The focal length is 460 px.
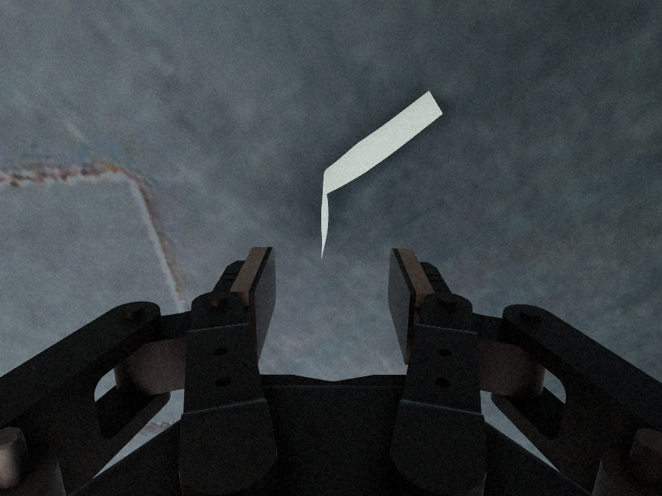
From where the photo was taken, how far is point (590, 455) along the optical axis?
0.087m

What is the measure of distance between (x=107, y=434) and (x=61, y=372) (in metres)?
0.021

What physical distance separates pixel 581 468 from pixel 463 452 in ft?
0.155

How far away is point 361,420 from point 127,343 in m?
0.053

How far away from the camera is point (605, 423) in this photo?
0.082m

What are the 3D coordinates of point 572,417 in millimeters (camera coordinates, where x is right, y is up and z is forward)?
(47, -33, 90)

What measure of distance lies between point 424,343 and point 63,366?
0.068 meters

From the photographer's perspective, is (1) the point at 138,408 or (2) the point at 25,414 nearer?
(2) the point at 25,414

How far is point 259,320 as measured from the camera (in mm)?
129

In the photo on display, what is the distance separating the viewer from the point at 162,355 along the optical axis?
10.7 centimetres

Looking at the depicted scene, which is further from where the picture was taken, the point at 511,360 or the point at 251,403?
the point at 511,360

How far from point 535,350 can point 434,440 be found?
0.048m

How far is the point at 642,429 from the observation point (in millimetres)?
73

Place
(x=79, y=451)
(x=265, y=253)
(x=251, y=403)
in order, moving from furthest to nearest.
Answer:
(x=265, y=253), (x=79, y=451), (x=251, y=403)

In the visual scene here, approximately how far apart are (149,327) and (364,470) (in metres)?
0.061

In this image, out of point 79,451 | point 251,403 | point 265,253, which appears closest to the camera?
point 251,403

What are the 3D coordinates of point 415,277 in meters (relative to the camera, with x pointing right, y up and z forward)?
(0.024, -0.009, 0.129)

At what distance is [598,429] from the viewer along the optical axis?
0.276 feet

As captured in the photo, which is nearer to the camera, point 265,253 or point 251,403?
point 251,403

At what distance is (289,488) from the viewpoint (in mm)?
63

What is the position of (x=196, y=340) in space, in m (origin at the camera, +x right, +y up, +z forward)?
(-0.025, -0.017, 0.087)

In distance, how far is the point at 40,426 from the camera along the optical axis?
80 mm

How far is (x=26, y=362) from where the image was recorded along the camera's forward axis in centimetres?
8.9
